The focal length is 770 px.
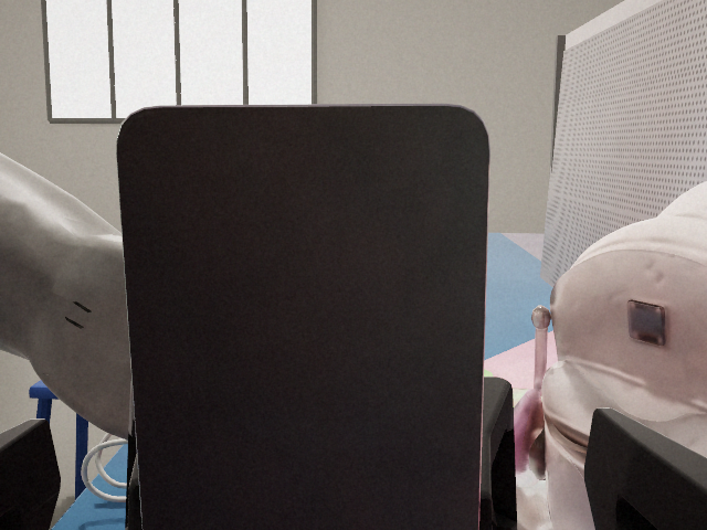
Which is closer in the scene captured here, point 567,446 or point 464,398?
point 464,398

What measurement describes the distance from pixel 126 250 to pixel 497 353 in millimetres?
948

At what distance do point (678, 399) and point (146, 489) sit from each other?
0.358 m

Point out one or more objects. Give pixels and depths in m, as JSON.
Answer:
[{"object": "white cable", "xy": [98, 447], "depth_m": 0.571}]

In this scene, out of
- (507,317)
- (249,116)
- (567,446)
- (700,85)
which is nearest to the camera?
(249,116)

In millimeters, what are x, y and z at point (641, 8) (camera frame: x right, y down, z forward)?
(432, -386, 1151)

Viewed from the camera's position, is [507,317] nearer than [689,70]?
No

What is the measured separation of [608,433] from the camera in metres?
0.115

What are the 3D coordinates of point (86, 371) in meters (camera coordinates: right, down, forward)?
(-0.135, 0.054, 0.386)

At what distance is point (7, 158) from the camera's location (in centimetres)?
46.2

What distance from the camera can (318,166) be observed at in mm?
162

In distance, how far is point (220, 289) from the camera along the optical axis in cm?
16.7

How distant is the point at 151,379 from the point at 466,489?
76 mm

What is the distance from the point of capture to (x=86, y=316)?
39.1 cm

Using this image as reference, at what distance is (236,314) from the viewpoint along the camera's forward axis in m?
0.168

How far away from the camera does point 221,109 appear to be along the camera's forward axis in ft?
0.524

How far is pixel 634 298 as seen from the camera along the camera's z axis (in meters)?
0.468

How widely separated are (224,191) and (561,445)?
384mm
